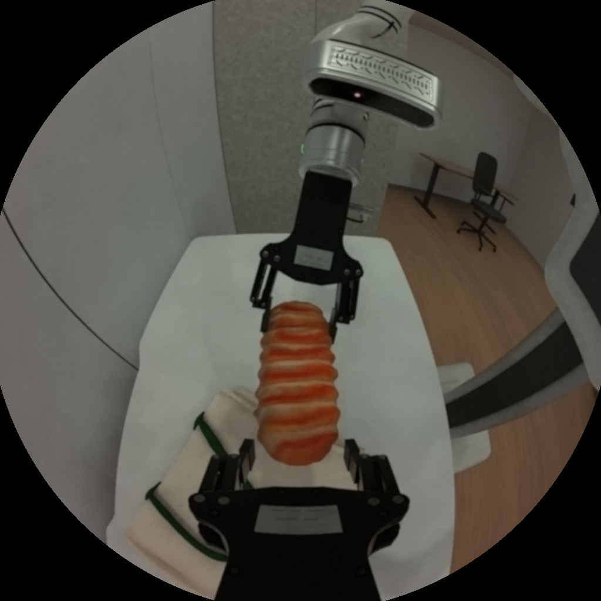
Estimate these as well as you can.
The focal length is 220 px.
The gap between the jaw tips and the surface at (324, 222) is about 0.17 m.
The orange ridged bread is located 0.06 m from the end effector's fingertips.
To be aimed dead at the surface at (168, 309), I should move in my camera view up.
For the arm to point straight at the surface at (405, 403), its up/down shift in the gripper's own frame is 0.05 m down.
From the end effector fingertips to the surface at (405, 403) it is 0.26 m.
